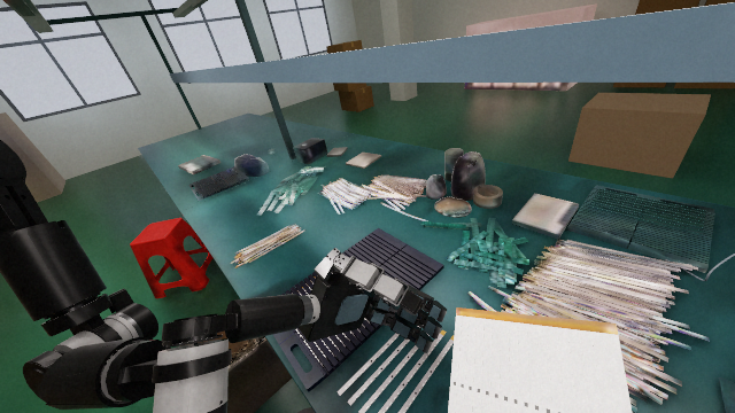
### I want to know how far the red plastic stool at (167, 241) is from the surface at (303, 351).
Best guess: 1.631m.

### I want to know how far the red plastic stool at (167, 241) is from the camera.
Its depth is about 1.767m.

### the depth at the surface at (410, 408)?
That's 0.513m.

